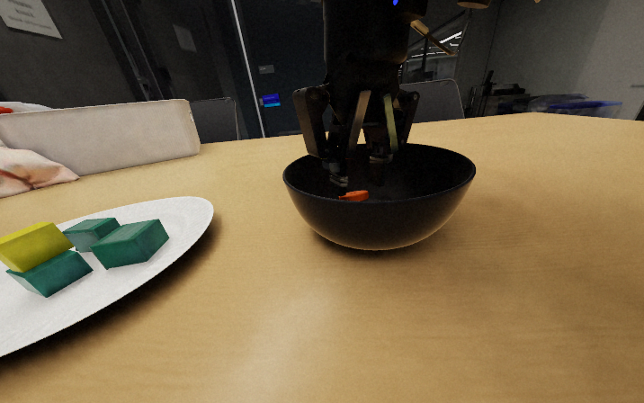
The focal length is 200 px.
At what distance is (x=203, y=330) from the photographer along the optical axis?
0.14 meters

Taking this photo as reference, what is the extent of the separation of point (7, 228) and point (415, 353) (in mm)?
557

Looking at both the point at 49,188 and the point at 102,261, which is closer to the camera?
the point at 102,261

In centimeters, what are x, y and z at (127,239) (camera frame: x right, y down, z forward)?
(-17.6, 3.6, 19.2)

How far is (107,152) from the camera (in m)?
0.58

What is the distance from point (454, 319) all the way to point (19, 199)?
78.4cm

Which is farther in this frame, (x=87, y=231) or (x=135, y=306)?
(x=87, y=231)

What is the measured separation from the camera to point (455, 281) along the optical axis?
0.14 meters

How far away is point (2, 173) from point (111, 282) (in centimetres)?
59.1

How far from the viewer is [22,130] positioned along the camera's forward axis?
50.2 cm

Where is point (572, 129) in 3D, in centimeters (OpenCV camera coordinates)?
(60.9, -17.1, 47.4)

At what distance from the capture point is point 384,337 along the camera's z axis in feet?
0.38

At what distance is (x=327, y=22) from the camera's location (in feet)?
0.56

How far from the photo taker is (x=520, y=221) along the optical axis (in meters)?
0.19

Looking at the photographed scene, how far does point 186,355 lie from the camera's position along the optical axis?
12.2cm

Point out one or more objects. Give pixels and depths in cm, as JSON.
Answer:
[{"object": "green block", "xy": [146, 234], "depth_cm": 20.6}, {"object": "pale pink crumpled cloth", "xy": [1, 183], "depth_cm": 46.6}, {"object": "white plastic bin", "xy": [59, 137], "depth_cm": 53.0}, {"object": "yellow block", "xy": [27, 252], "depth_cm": 17.1}]

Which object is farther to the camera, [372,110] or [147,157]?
[147,157]

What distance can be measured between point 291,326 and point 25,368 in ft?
0.53
